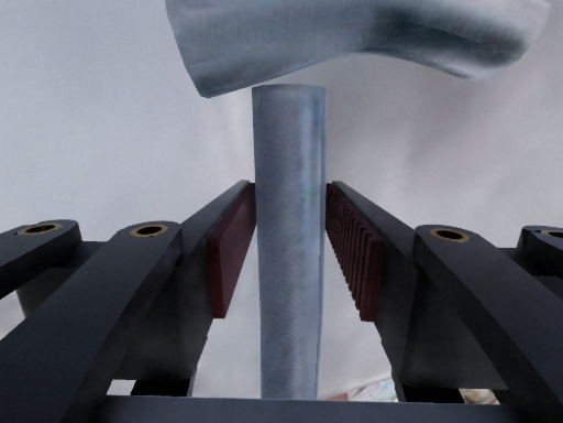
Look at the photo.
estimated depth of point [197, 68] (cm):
8.3
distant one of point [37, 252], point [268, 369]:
point [268, 369]
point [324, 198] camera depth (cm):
11.7
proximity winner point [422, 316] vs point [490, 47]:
point [422, 316]
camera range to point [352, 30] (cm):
8.6
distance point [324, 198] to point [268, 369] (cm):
9.2
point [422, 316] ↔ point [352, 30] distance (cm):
8.9
